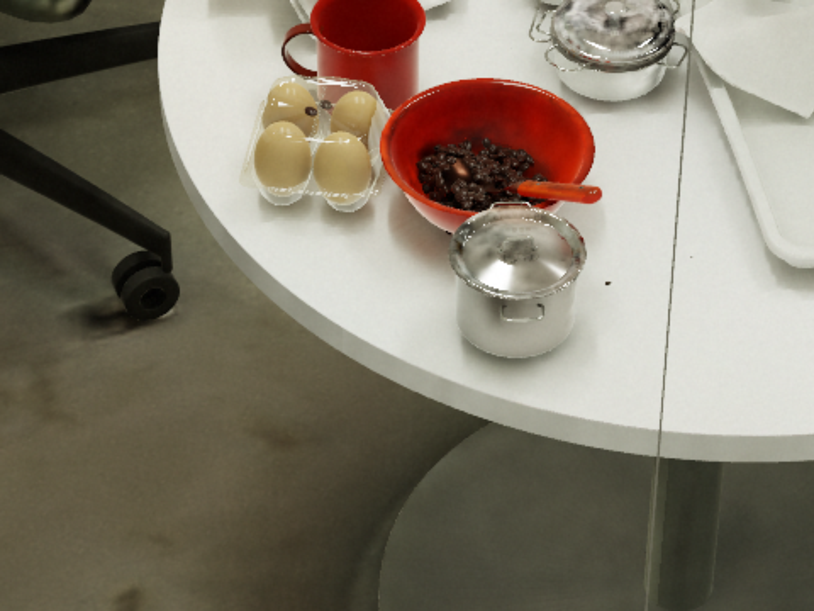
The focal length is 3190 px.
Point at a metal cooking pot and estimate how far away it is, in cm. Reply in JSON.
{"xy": [553, 316], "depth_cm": 231.8}
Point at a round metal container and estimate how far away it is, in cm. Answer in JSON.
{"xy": [626, 82], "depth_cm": 254.0}
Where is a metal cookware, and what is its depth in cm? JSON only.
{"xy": [523, 263], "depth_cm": 231.1}
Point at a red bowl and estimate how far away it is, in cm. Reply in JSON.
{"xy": [506, 106], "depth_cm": 248.7}
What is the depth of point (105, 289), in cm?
342.3
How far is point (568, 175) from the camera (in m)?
2.450
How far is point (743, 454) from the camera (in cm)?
230.0
